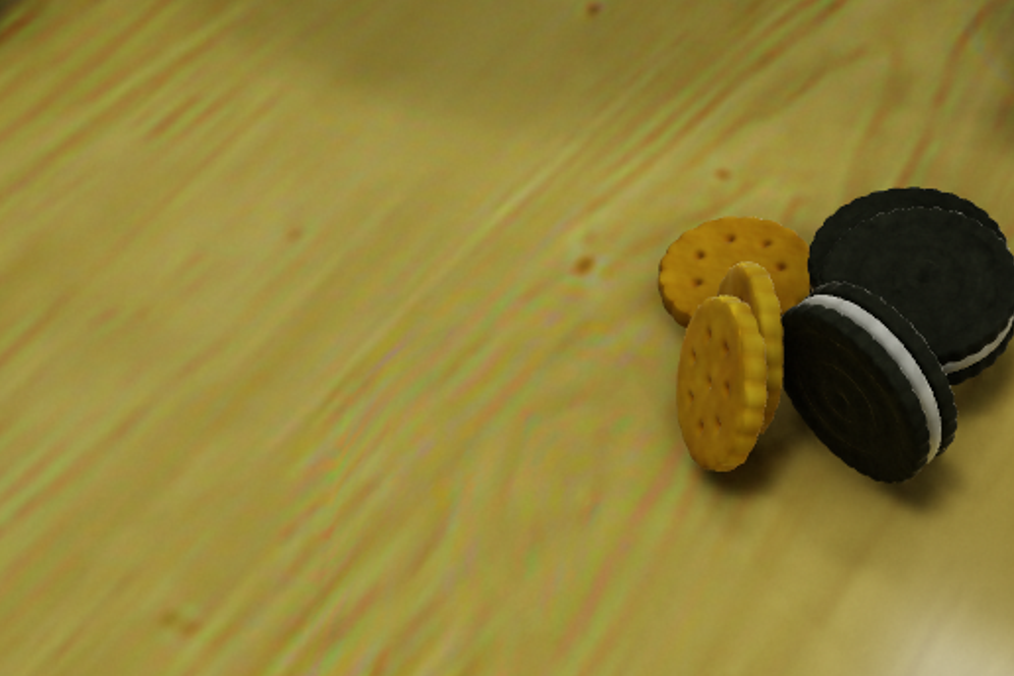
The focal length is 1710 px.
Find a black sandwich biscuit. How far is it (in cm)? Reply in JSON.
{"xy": [838, 358], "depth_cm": 31.9}
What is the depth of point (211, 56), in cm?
44.5
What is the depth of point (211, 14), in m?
0.456
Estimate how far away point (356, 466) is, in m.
0.356
